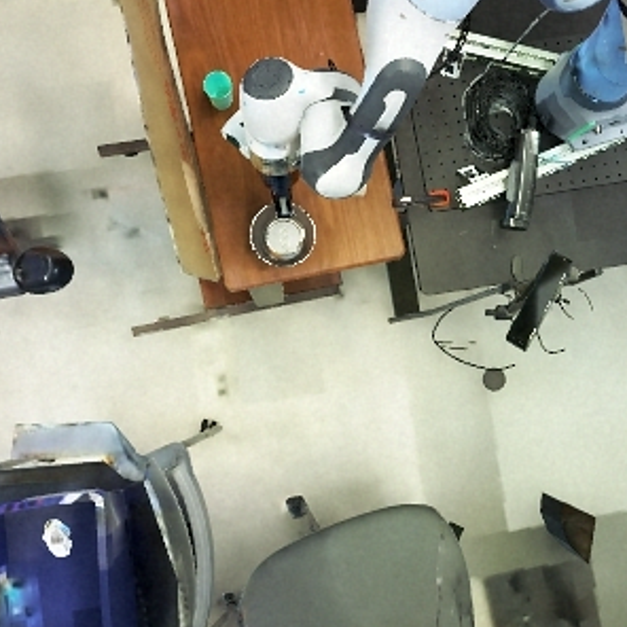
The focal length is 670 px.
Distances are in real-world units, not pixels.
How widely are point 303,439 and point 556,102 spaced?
123.6cm

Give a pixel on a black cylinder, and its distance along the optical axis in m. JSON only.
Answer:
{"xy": [520, 166], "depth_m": 1.229}

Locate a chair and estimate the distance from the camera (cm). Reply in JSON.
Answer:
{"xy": [172, 617], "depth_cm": 152.6}

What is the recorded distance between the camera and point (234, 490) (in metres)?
2.038

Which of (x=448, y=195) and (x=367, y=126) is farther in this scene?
(x=448, y=195)

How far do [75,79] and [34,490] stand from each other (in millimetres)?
1250

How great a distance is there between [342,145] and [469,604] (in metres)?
1.140

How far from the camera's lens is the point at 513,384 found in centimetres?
208.3

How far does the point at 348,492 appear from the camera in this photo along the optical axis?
204.3 cm

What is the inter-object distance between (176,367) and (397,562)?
91.8 centimetres

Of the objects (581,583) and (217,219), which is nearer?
(217,219)

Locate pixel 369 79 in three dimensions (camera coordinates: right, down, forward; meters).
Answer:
(0.069, -0.282, 0.829)

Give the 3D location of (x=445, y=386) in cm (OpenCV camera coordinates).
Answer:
(41.7, 23.0, 207.8)

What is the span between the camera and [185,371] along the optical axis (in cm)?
206.6

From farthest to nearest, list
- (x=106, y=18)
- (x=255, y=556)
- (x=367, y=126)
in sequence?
(x=106, y=18) > (x=255, y=556) > (x=367, y=126)

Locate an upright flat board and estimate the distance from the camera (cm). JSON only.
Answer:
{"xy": [140, 34], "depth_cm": 122.6}

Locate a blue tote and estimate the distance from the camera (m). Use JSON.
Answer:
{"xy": [49, 570], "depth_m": 1.520}

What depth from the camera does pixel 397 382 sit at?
2.076 m

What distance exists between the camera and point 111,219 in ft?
6.896

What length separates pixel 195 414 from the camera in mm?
2056

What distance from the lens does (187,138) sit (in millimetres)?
1368
